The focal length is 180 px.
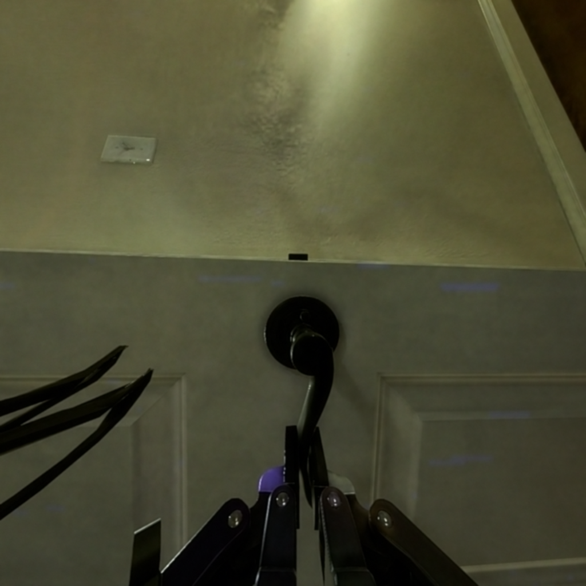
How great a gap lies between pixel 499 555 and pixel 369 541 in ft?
0.936

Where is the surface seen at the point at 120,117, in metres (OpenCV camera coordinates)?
(-0.474, -0.483, 0.482)

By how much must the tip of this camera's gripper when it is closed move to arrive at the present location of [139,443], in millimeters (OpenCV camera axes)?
(-145, 36, 39)

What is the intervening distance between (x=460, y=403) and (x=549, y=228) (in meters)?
0.679

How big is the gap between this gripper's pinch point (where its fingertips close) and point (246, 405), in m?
0.062

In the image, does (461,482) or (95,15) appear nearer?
(461,482)

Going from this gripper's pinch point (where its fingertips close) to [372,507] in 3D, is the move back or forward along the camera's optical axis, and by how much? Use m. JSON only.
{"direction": "back", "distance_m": 0.047}

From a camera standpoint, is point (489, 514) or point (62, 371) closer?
point (62, 371)

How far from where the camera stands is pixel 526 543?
0.606ft

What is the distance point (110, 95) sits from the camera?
499 mm

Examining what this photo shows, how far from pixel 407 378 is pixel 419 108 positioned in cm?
83.6

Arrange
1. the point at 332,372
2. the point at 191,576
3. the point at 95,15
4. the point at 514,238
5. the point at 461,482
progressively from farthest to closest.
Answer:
the point at 95,15 → the point at 514,238 → the point at 461,482 → the point at 332,372 → the point at 191,576

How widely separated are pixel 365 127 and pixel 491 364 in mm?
672

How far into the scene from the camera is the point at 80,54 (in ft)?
1.741

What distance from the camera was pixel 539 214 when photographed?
490 mm

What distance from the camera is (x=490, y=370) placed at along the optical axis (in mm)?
170

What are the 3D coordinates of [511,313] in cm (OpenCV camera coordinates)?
(20.9, 1.9, 16.8)

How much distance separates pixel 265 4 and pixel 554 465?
4.523 ft

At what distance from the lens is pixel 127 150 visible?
1.478 ft

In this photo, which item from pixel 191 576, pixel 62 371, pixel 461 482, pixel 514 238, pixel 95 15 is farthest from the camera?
pixel 95 15

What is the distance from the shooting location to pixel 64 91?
492mm

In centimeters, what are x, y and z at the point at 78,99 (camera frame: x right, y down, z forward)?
(-59.6, -53.6, 48.8)

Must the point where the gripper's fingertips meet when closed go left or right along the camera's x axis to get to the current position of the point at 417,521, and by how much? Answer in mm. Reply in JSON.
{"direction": "right", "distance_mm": 118}

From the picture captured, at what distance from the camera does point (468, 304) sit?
0.165 m

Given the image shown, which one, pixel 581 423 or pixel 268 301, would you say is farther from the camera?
pixel 581 423

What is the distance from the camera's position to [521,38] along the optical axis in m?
0.674

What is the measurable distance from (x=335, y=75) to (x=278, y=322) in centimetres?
86.8
